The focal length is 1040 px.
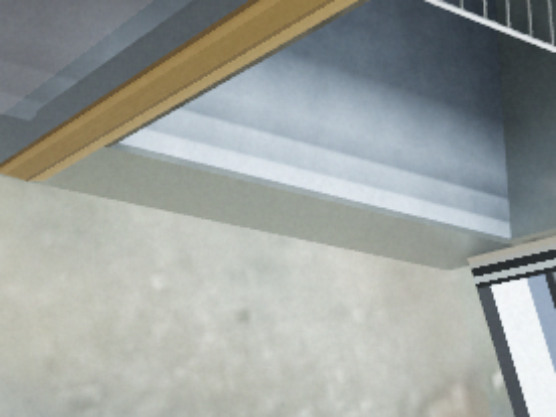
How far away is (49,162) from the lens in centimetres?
82.1

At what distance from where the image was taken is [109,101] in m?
0.702

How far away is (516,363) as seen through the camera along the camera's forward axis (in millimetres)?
1206

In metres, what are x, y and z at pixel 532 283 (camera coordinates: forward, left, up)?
(1.169, -0.283, -0.082)

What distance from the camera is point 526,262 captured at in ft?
3.840

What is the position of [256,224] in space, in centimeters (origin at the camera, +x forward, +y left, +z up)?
(111.1, 2.3, -1.7)

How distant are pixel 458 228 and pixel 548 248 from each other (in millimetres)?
105

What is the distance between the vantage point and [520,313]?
118.9cm

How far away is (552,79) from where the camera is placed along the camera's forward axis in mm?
1163

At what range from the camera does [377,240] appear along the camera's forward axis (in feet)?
3.825

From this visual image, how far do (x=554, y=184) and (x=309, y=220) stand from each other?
273 mm

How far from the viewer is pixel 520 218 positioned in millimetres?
1166

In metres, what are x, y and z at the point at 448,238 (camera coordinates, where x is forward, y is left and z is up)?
(1.152, -0.187, -0.033)

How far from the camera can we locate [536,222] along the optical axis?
3.760 feet

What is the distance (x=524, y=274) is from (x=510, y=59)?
253mm
